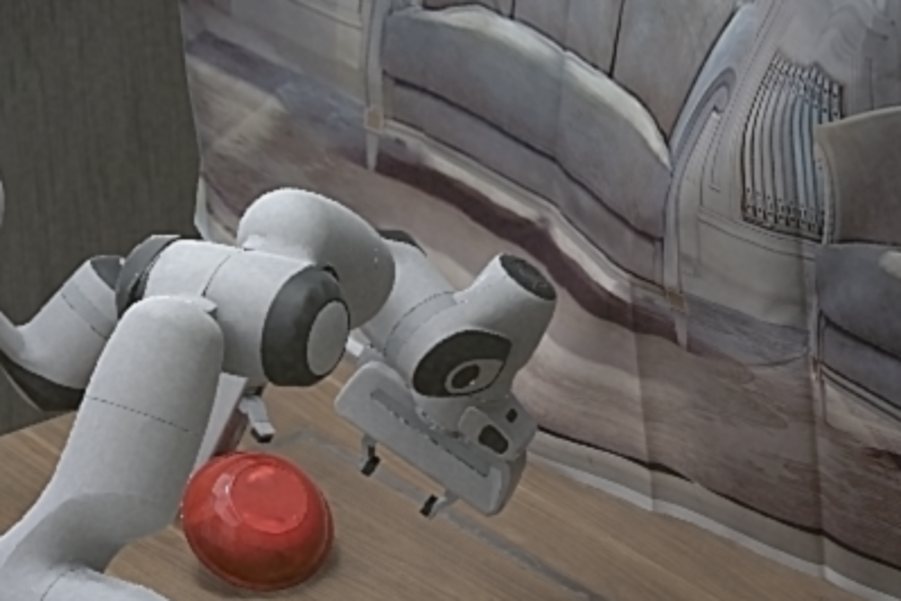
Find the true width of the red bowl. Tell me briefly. Around 0.5 ft across.
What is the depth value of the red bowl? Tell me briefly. 14.4 ft from the camera.
